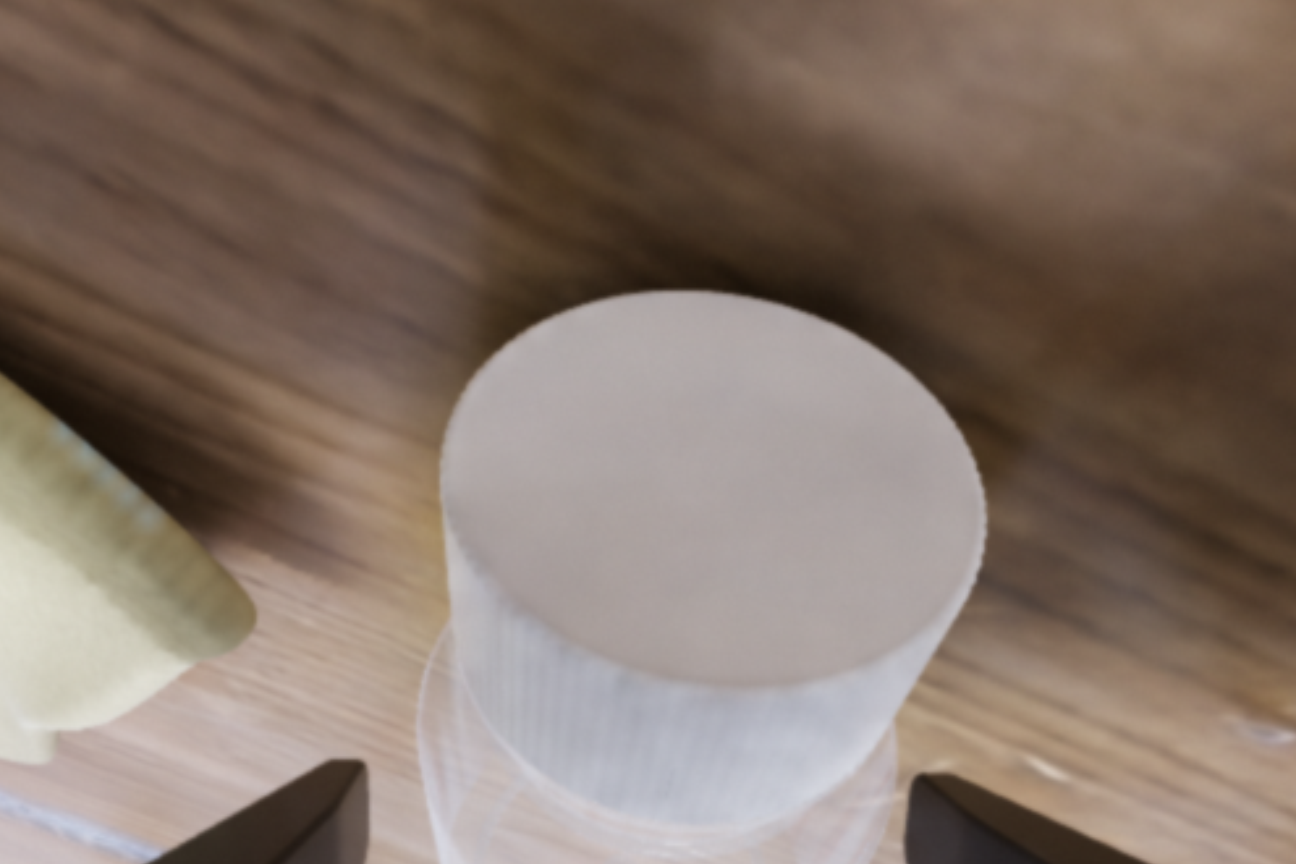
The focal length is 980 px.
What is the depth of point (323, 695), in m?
0.161
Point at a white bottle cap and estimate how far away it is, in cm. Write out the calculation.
Position in the image: (794, 540)
Opposite edges: (456, 405), (912, 685)
Size in pixels = sqrt((912 - 456)^2 + (685 - 405)^2) = 535 px
Physical size: about 3.5 cm
Distance = focal length * physical size / size in pixels = 980 * 3.5 / 535 = 6.4 cm
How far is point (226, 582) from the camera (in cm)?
11.2
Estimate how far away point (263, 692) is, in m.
0.165
